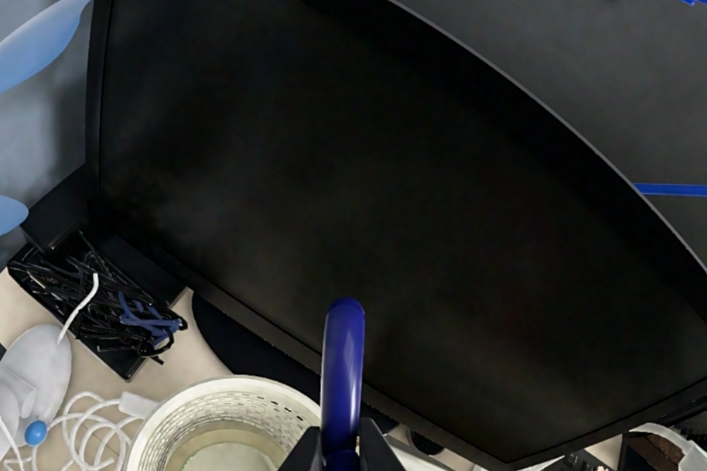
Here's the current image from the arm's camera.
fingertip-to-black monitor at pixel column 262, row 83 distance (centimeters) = 16.4
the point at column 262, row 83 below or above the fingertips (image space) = above
